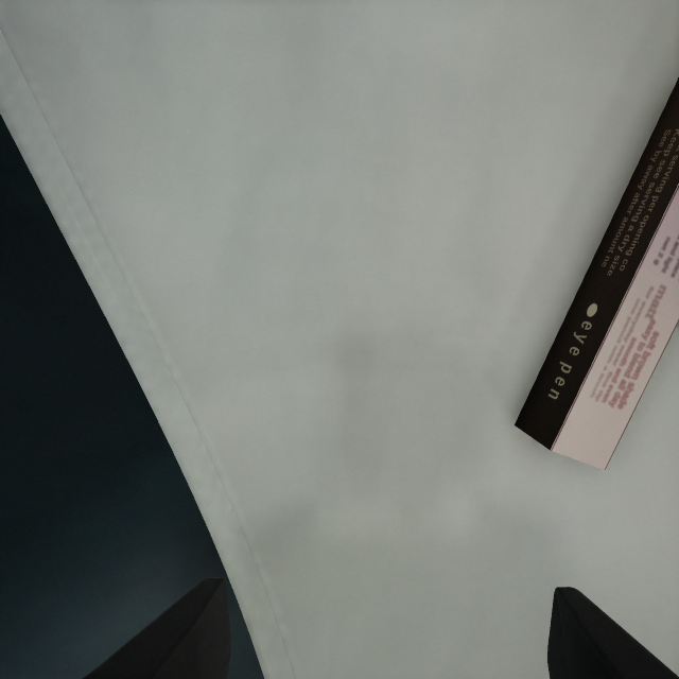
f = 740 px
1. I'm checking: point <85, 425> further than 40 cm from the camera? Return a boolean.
true
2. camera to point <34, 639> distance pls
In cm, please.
Looks like 99.7 cm.
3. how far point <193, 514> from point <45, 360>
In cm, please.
About 29.0 cm, straight-line.
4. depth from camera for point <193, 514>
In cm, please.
Roughly 101.8 cm.
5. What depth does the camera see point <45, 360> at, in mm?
I'd say 911 mm.
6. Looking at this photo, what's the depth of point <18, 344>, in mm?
The depth is 897 mm.
